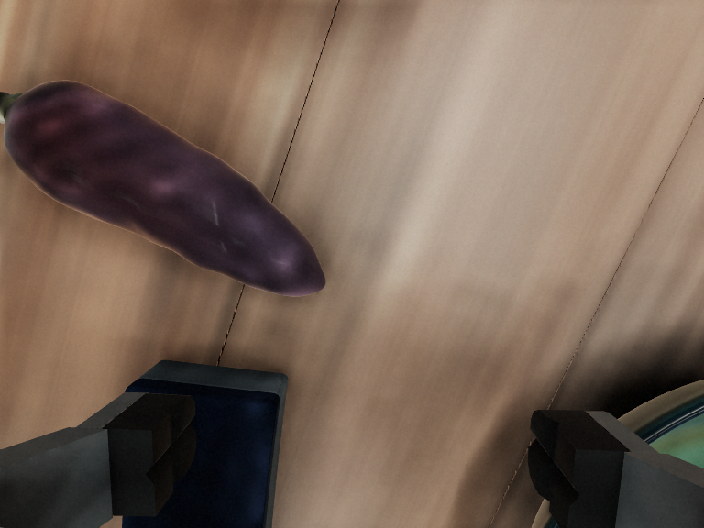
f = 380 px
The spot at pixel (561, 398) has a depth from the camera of 17.3 cm.
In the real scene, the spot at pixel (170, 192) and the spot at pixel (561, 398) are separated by 18.5 cm, point to point.
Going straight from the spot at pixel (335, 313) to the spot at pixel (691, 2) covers 18.9 cm.
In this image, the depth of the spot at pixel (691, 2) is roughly 14.7 cm.
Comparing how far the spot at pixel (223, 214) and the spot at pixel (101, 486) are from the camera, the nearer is the spot at pixel (101, 486).
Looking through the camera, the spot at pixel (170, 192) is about 12.5 cm away.
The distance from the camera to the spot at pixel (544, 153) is 15.7 cm.
